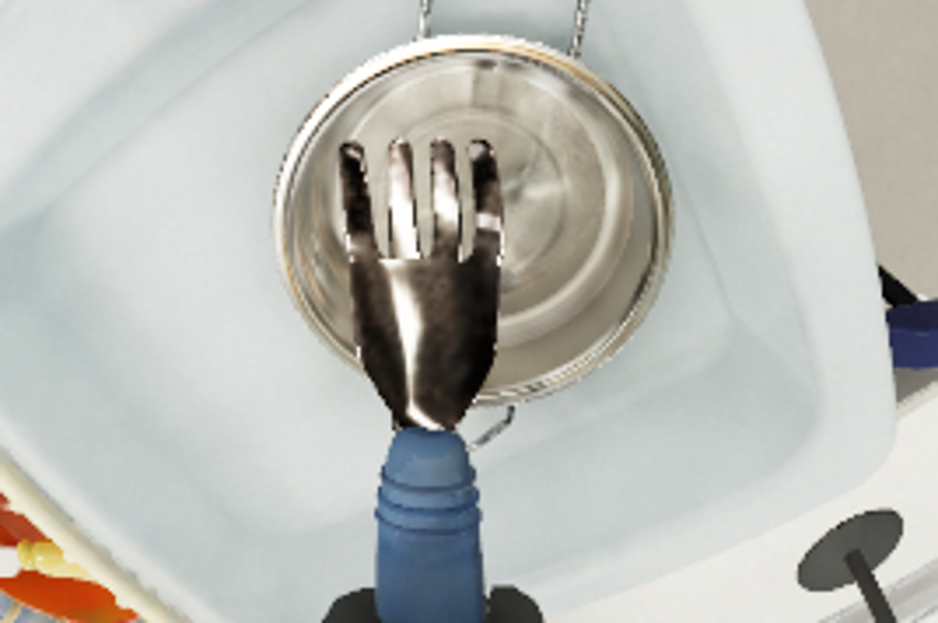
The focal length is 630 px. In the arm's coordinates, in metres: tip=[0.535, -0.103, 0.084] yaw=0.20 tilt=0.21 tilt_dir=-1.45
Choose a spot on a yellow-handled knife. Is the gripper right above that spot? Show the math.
Yellow-handled knife: at (29, 558)
Going straight down, the gripper lands at: (447, 386)
Offset right in the picture ≈ -0.170 m
Offset up in the picture ≈ -0.059 m
Picture right, in the arm's axes = (cos(yaw), sin(yaw)) = (cos(0.20), sin(0.20)) = (0.980, 0.199)
Picture up, in the arm's axes = (-sin(yaw), cos(yaw)) = (-0.199, 0.980)
Move = offset right × picture right + offset up × picture up = -0.170 × (0.980, 0.199) + (-0.059) × (-0.199, 0.980) = (-0.155, -0.092) m
Target = tip + move = (0.535, -0.103) + (-0.155, -0.092) = (0.380, -0.195) m
Length of the move = √((-0.155)² + (-0.092)²) = 0.180 m
Lined up (within 0.02 m)? 0.180 ≥ 0.02, so no
